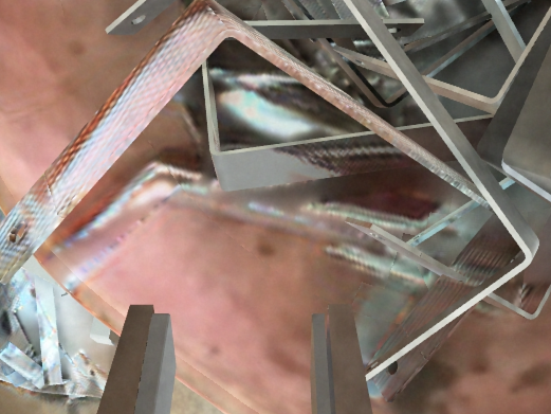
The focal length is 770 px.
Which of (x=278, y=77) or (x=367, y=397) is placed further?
(x=278, y=77)

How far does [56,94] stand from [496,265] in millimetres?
186

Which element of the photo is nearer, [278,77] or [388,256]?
[388,256]

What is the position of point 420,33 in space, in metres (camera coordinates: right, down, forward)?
(0.062, -0.074, 0.327)

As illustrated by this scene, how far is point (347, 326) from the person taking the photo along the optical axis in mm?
130

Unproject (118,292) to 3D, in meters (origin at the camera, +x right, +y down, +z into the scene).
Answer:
(-0.056, 0.031, 0.279)

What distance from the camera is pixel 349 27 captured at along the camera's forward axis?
0.932 ft

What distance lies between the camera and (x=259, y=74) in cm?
33.6

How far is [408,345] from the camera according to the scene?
0.25 meters

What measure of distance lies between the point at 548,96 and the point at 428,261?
0.07 m

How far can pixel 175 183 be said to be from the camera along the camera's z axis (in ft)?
1.05

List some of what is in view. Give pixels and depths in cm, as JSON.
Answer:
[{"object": "metal strip", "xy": [25, 370], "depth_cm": 74.7}, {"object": "bracket", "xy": [493, 105], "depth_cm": 24.9}]

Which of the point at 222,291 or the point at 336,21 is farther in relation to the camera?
the point at 222,291

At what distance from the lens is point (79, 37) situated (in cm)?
32.3

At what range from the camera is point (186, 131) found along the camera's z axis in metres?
0.33

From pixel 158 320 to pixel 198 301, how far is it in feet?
0.55

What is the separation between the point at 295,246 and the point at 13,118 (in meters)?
0.12

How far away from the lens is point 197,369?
0.27 metres
